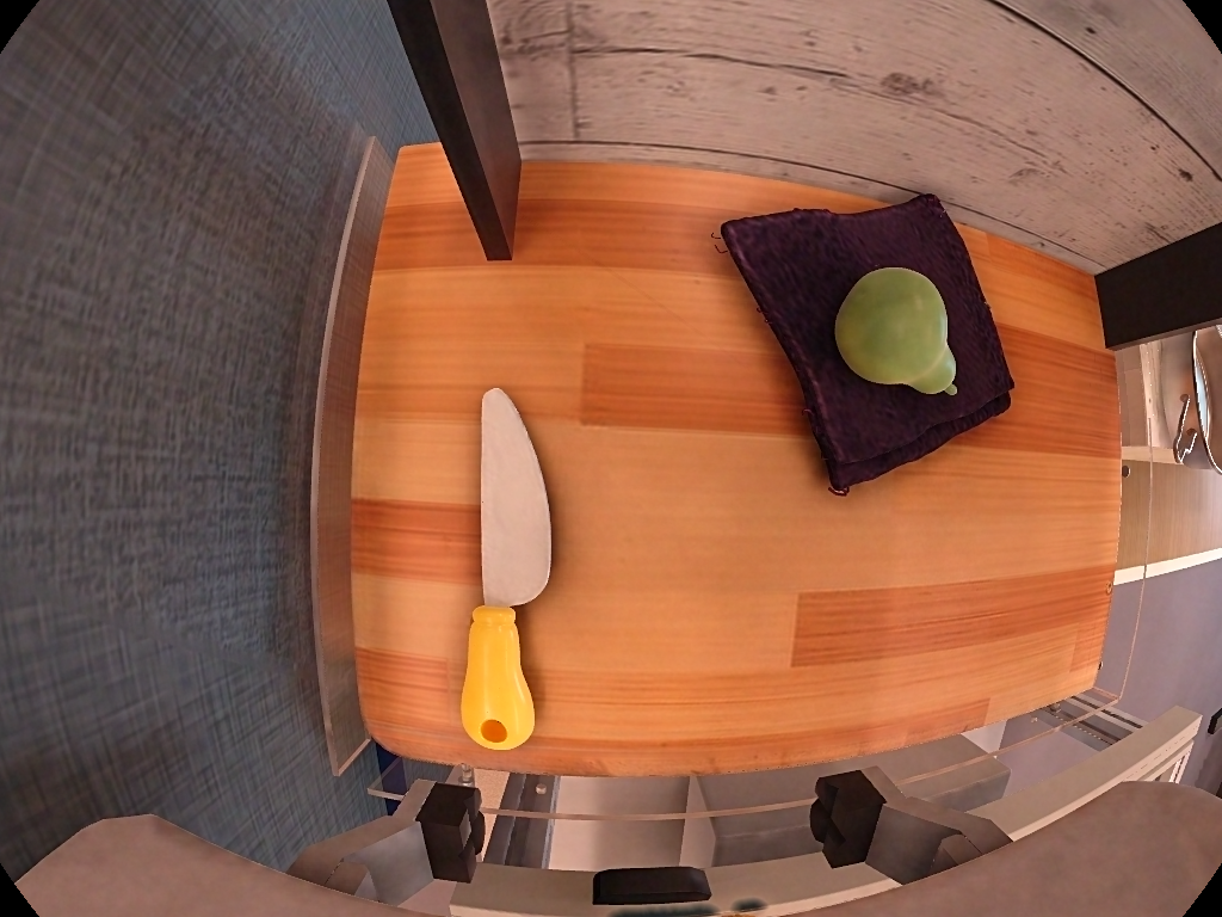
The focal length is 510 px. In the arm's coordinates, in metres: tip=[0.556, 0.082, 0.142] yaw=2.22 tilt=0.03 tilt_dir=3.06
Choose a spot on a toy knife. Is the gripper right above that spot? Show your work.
Toy knife: at (499, 691)
Going straight down, the gripper lands at: (632, 682)
Gap right in the image ≈ -0.046 m
Gap up in the image ≈ 0.002 m
Image right, in the arm's axes = (cos(yaw), sin(yaw)) = (cos(2.22), sin(2.22)) = (-0.605, 0.797)
Image up, in the arm's axes = (-sin(yaw), cos(yaw)) = (-0.797, -0.605)
Move = gap right · image right + gap up · image up = -0.046 · (-0.605, 0.797) + 0.002 · (-0.797, -0.605) = (0.026, -0.038) m
New position = tip + move = (0.556, 0.082) + (0.026, -0.038) = (0.582, 0.044) m
Distance to move = √(0.026² + (-0.038)²) = 0.046 m
Lined up (within 0.02 m)? 0.046 ≥ 0.02, so no
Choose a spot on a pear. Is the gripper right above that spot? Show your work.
Pear: at (893, 318)
Going straight down, the gripper lands at: (632, 682)
Gap right in the image ≈ 0.075 m
Gap up in the image ≈ 0.123 m
Image right, in the arm's axes = (cos(yaw), sin(yaw)) = (cos(2.22), sin(2.22)) = (-0.605, 0.797)
Image up, in the arm's axes = (-sin(yaw), cos(yaw)) = (-0.797, -0.605)
Move = gap right · image right + gap up · image up = 0.075 · (-0.605, 0.797) + 0.123 · (-0.797, -0.605) = (-0.143, -0.015) m
New position = tip + move = (0.556, 0.082) + (-0.143, -0.015) = (0.413, 0.067) m
Distance to move = √((-0.143)² + (-0.015)²) = 0.144 m
Lined up (within 0.02 m)? 0.144 ≥ 0.02, so no
